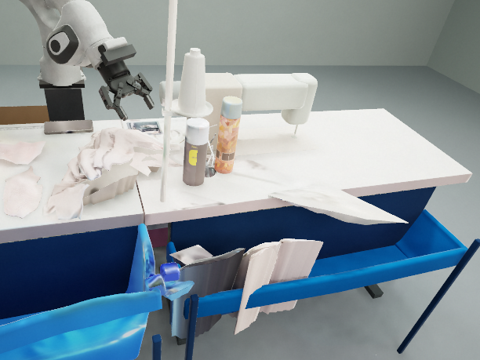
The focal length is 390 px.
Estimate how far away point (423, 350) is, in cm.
168.9
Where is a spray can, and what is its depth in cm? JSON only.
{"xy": [221, 158], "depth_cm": 119.4}
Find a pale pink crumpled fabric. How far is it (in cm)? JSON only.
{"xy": [119, 152], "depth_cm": 107.8}
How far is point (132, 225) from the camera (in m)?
1.047
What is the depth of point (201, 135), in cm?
105.3
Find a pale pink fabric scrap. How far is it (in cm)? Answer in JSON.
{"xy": [23, 202], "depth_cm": 98.9}
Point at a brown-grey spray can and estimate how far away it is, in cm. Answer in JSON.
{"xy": [196, 153], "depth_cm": 108.5}
